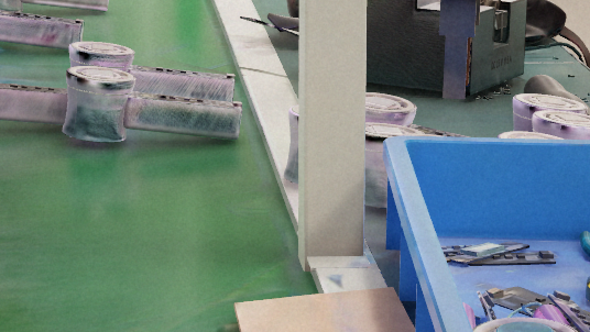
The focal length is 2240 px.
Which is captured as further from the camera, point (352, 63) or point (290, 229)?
point (290, 229)

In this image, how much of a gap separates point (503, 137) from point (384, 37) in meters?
0.45

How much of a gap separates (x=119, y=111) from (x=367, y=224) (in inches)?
13.41

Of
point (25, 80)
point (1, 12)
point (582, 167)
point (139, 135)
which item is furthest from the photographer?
point (1, 12)

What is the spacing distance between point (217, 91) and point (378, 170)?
0.39 meters

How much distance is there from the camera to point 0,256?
153.8cm

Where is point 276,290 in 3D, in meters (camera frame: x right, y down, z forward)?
(-0.012, 0.082, 1.469)

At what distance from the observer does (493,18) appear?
2042 mm

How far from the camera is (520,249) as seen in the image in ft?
4.95

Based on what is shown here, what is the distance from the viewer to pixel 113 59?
6.451 ft

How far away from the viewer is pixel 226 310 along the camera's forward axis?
1425mm

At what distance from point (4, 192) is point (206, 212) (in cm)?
16.4

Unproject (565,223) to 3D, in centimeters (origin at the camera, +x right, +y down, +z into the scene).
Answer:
(18.7, 4.0, 154.6)

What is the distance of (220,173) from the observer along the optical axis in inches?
70.14

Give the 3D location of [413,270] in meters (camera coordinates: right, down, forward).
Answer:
(0.074, 0.066, 1.405)

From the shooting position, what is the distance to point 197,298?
57.07 inches

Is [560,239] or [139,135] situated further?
[139,135]

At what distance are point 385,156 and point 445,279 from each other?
30.5 centimetres

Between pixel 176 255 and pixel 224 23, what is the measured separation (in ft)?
2.86

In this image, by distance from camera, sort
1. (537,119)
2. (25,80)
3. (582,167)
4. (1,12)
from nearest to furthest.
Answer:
(582,167)
(537,119)
(25,80)
(1,12)

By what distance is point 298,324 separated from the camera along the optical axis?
53.25 inches

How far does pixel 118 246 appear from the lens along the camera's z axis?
156.7 cm

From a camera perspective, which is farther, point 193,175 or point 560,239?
point 193,175
